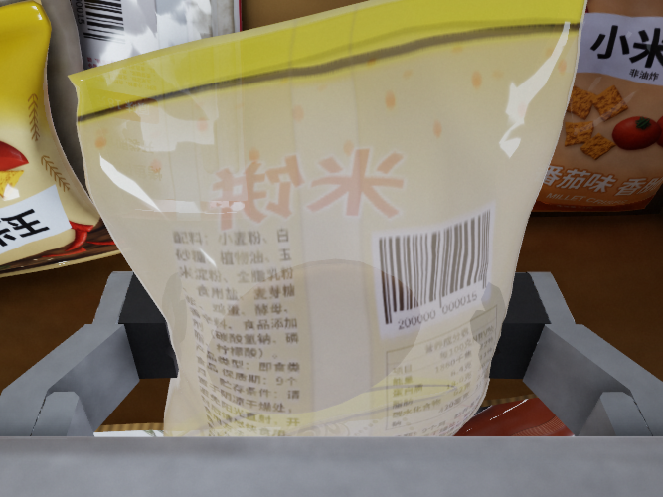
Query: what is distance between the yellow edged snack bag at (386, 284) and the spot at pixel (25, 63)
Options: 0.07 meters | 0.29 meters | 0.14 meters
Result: 0.14 meters
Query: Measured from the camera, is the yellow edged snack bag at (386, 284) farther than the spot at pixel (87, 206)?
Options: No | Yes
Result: No
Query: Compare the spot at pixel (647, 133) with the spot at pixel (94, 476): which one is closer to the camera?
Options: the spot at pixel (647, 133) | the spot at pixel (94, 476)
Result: the spot at pixel (94, 476)
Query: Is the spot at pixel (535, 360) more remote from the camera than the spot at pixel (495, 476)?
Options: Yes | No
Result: Yes
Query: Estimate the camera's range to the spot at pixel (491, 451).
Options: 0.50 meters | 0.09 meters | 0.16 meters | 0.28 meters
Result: 0.09 meters
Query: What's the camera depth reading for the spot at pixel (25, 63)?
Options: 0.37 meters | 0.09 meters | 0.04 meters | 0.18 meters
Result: 0.18 meters
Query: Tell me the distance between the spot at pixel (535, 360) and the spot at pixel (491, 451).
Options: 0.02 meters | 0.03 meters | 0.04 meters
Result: 0.04 meters
